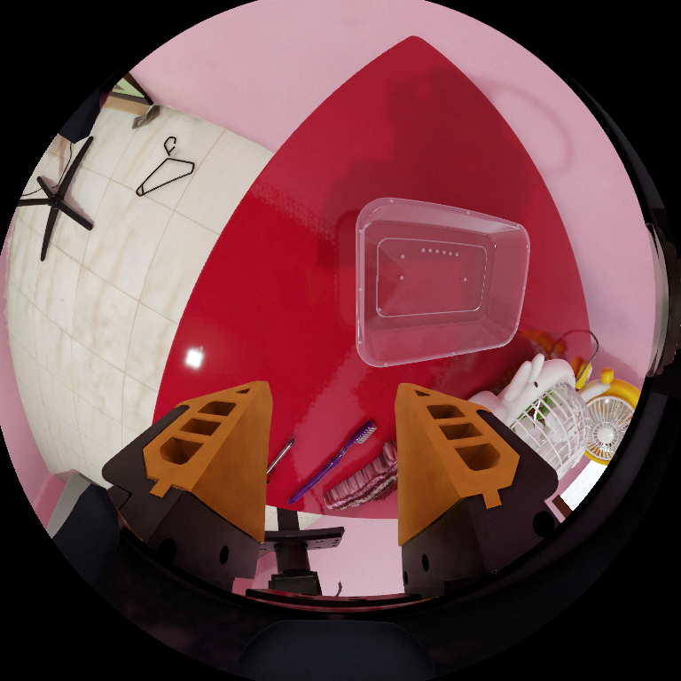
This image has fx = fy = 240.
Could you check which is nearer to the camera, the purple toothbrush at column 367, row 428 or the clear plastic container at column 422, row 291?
the clear plastic container
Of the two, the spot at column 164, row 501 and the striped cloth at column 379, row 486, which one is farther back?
the striped cloth at column 379, row 486
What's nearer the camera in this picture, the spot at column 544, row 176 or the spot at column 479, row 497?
the spot at column 479, row 497
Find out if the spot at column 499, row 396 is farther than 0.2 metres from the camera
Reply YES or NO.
YES
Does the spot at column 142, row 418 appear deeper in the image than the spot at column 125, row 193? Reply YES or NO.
YES
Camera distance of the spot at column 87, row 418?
~0.849 metres
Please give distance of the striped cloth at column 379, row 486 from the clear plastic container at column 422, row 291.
~0.249 metres
